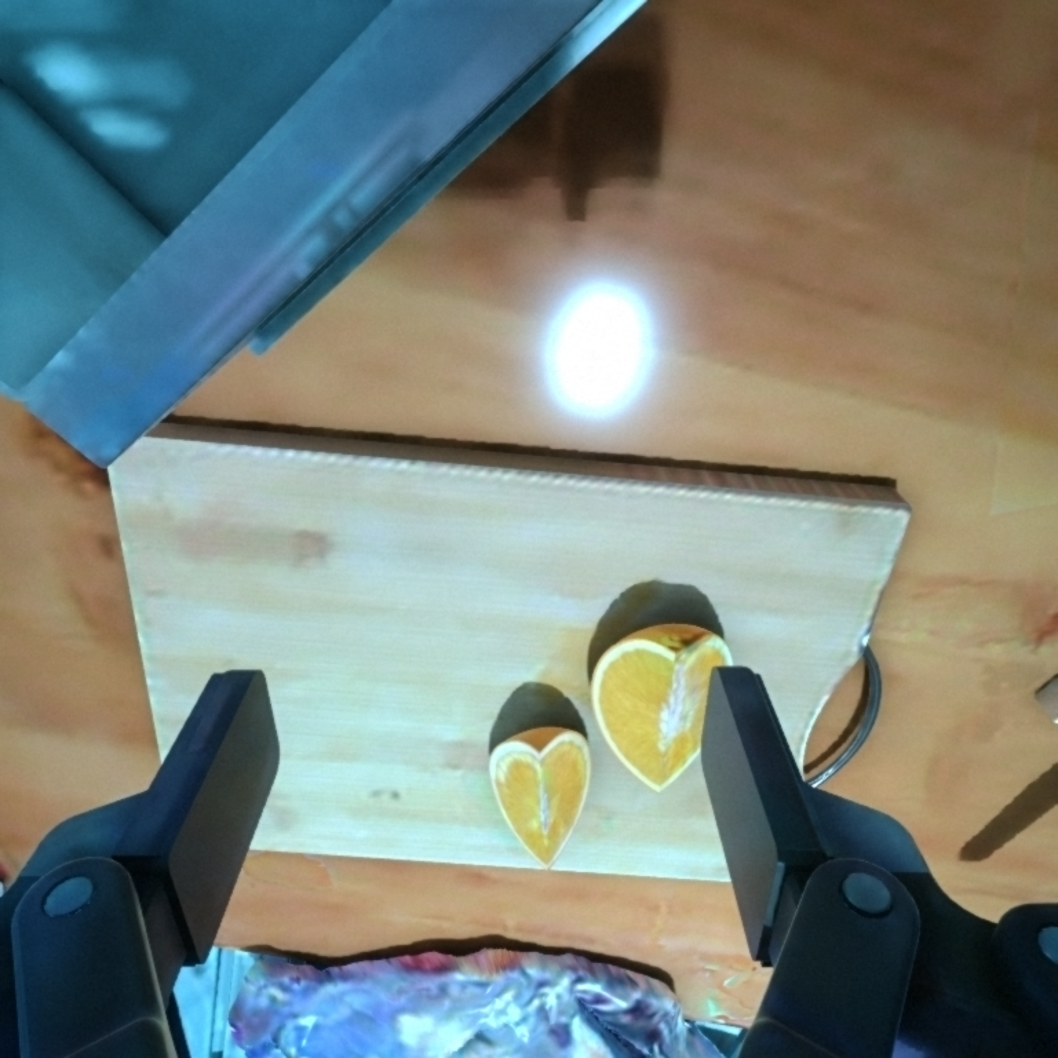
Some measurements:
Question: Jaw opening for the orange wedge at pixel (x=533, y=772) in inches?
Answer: 1.8 inches

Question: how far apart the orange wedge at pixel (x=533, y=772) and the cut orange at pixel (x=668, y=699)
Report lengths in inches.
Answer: 2.9 inches

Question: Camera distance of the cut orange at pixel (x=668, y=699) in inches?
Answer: 12.5 inches

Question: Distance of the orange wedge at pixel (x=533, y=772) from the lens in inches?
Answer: 13.6 inches

